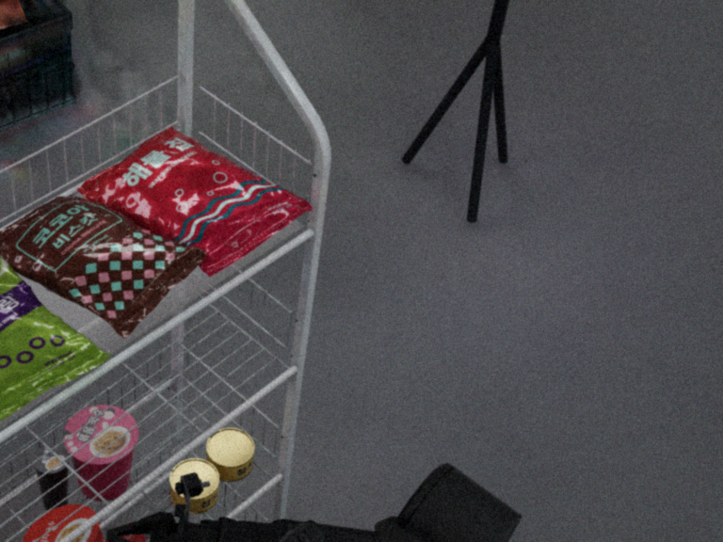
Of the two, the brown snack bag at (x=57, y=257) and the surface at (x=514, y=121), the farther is the surface at (x=514, y=121).
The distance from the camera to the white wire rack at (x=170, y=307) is 150 centimeters.
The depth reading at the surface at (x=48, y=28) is 289 centimeters.
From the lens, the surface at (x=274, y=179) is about 297 centimeters away.
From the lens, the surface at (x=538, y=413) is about 258 centimeters away.
